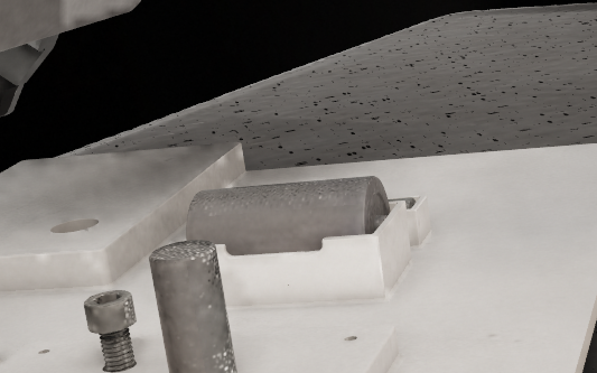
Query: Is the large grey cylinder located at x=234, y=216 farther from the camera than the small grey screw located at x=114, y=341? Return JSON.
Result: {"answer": true}
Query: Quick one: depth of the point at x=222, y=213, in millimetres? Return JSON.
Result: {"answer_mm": 466}
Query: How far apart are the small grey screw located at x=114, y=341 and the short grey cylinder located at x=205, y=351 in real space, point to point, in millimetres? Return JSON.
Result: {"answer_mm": 54}
